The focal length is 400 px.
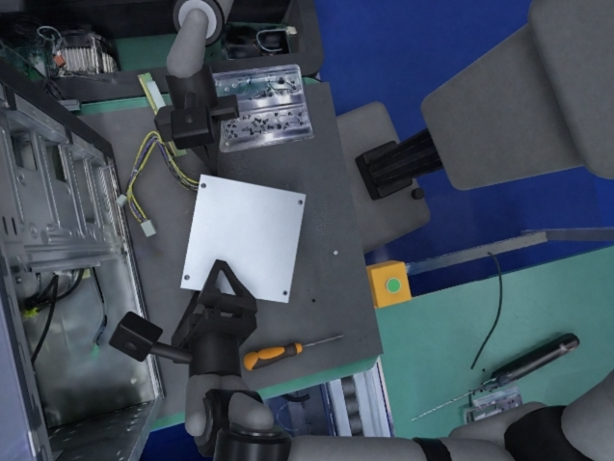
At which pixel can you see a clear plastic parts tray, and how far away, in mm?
(244,82), 619 mm

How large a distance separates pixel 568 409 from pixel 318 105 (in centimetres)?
50.9

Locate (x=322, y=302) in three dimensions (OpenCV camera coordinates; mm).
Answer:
(25, 114, 640)

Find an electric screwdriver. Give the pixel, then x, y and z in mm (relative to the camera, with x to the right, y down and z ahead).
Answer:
[545, 351], at (470, 238, 787)

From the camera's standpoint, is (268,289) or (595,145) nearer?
(595,145)

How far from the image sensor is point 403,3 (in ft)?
5.292

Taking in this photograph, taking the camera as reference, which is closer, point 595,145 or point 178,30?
point 595,145

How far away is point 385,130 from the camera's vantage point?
1.385 meters

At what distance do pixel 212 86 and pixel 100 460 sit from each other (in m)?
0.442

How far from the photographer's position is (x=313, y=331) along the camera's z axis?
63.6cm

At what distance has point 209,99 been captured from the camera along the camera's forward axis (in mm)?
494

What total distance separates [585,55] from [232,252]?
426mm

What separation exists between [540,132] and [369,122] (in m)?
0.954

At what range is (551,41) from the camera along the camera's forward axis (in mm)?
367

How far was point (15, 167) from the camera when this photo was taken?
12.66 inches

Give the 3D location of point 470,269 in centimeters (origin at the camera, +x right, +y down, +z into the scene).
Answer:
(67.5, 16.0, 164.6)

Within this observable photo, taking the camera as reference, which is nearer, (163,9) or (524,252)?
(163,9)

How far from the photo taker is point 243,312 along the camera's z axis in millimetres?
468

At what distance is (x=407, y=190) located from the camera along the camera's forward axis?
4.580ft
